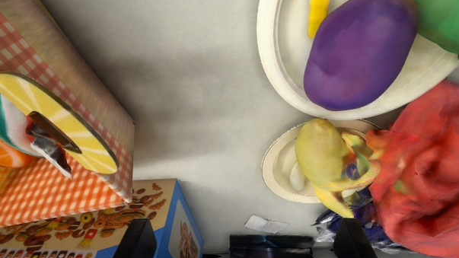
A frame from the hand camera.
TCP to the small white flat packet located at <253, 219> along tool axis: 0.18 m
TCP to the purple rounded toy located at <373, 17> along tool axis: 0.08 m
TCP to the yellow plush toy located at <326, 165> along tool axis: 0.09 m
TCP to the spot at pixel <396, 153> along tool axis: 0.13 m
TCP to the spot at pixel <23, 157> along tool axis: 0.12 m
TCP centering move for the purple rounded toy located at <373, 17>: right: 0.08 m; up: 0.08 m
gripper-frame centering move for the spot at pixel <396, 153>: right: 0.17 m; down: 0.06 m
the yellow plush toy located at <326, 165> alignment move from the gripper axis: right: 0.08 m; down: 0.05 m
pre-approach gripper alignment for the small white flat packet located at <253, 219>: right: 0.02 m; down: 0.24 m
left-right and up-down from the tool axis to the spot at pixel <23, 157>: left: 0.24 m; down: 0.06 m
